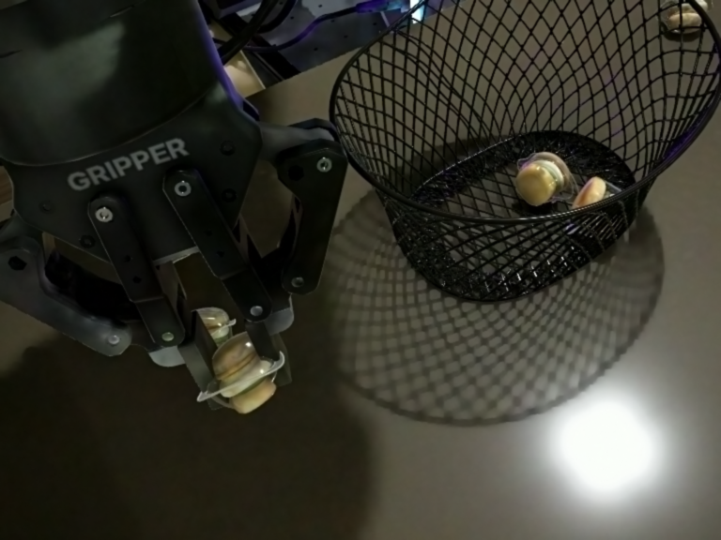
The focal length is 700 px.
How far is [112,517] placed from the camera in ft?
1.177

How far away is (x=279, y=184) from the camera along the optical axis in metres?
0.480

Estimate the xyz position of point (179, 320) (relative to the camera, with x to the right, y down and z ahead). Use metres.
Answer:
(-0.067, 0.019, 0.261)

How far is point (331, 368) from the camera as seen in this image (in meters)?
0.389

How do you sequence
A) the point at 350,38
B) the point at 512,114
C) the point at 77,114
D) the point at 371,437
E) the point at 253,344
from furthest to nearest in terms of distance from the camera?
the point at 350,38, the point at 512,114, the point at 371,437, the point at 253,344, the point at 77,114

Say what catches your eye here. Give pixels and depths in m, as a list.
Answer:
- black mesh basket (621, 203): 0.329 m
- packaged hamburger (544, 176): 0.408 m

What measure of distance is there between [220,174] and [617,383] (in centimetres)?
23.5

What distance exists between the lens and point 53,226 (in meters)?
0.231

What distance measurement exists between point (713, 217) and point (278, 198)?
26.9 cm

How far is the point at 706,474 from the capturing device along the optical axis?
32.4cm

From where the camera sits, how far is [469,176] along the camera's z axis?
1.478ft

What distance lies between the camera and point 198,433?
1.242 ft

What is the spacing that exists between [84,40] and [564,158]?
34.0 cm

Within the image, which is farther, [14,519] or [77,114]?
[14,519]

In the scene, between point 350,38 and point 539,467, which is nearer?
point 539,467

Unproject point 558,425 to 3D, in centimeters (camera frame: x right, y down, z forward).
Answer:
(9.8, 7.7, 34.9)

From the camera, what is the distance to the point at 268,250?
446 millimetres

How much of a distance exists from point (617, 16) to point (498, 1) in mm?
93
